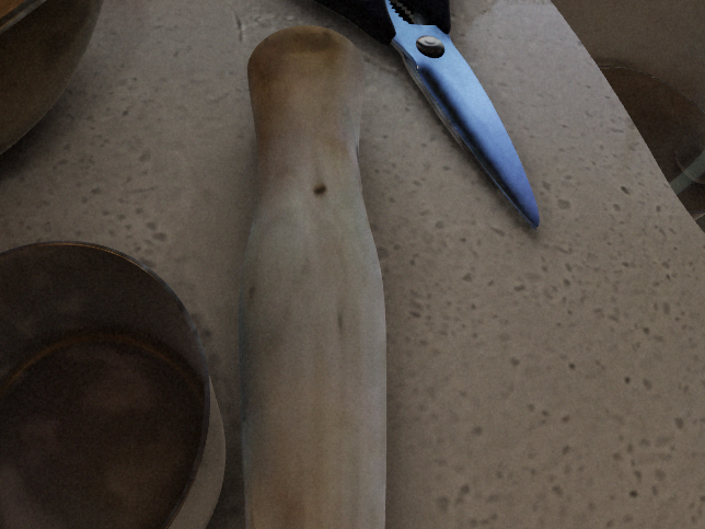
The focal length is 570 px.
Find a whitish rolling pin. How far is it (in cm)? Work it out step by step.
Position in the image: (308, 305)
Edge pixels: (239, 383), (386, 383)
Size in pixels = 386 - 239 = 147 px
Real size: about 3.5 cm
Depth = focal length * real size / size in pixels = 570 * 3.5 / 147 = 13.6 cm
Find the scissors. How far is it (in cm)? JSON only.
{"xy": [428, 54], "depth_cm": 21.7}
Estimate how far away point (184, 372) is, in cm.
16.1
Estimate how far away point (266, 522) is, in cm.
11.5
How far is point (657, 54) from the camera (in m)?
0.44
